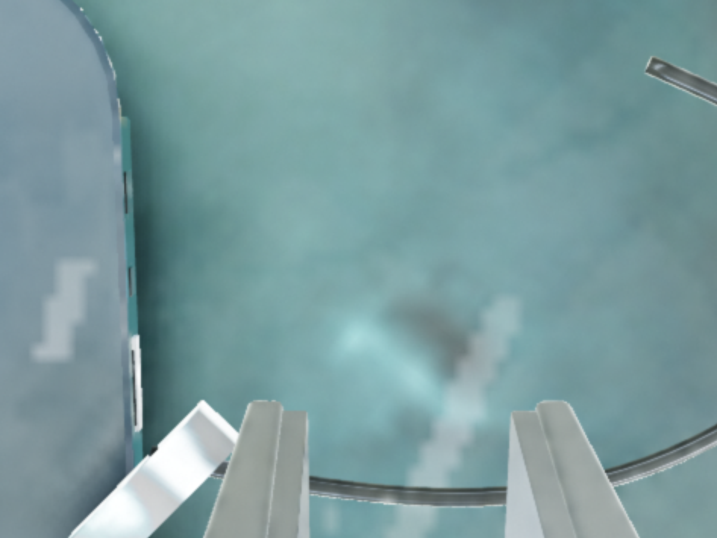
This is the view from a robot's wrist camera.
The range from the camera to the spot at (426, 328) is 23 centimeters.
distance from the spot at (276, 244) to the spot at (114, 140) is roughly 4 centimeters
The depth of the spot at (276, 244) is 23 centimeters.
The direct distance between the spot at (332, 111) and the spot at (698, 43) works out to 7 centimeters.
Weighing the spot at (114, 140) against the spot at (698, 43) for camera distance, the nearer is the spot at (114, 140).
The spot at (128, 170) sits 22 centimeters from the camera.
